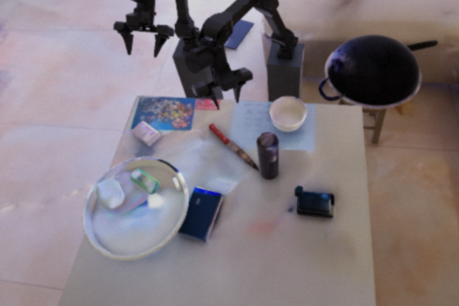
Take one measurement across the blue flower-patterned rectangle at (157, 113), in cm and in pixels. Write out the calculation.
Actual size ≈ 22.5 cm
Edges: (135, 113), (193, 114)
Apparent size = √((193 - 135)² + (114 - 113)²) = 58 px
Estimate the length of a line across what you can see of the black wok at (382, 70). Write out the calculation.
Actual size ≈ 34.3 cm
Edges: (328, 65), (419, 74)
Apparent size = √((419 - 328)² + (74 - 65)²) = 91 px
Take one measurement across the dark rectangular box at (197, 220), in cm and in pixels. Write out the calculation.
Actual size ≈ 15.4 cm
Edges: (191, 238), (209, 189)
Apparent size = √((209 - 191)² + (238 - 189)²) = 52 px
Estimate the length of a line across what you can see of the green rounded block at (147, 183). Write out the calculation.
Actual size ≈ 9.5 cm
Edges: (132, 173), (157, 190)
Apparent size = √((157 - 132)² + (190 - 173)²) = 30 px
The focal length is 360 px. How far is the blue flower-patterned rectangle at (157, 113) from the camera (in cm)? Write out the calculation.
Depth = focal length × actual size / apparent size = 360 × 22.5 / 58 = 139.7 cm
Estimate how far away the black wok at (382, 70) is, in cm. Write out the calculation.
Depth = focal length × actual size / apparent size = 360 × 34.3 / 91 = 135.7 cm
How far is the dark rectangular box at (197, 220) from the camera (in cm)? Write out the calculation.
Depth = focal length × actual size / apparent size = 360 × 15.4 / 52 = 106.6 cm
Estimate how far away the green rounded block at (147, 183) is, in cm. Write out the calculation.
Depth = focal length × actual size / apparent size = 360 × 9.5 / 30 = 114.0 cm
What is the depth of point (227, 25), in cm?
100.7
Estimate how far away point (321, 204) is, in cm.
104.3
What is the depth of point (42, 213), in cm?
169.7
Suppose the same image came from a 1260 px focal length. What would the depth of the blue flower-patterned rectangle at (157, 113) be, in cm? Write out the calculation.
Depth = focal length × actual size / apparent size = 1260 × 22.5 / 58 = 488.8 cm
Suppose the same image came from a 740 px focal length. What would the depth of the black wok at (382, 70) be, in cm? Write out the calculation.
Depth = focal length × actual size / apparent size = 740 × 34.3 / 91 = 278.9 cm
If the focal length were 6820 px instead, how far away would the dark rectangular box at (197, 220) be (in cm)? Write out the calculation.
Depth = focal length × actual size / apparent size = 6820 × 15.4 / 52 = 2019.8 cm
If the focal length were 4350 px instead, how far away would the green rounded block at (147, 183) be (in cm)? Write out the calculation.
Depth = focal length × actual size / apparent size = 4350 × 9.5 / 30 = 1377.5 cm
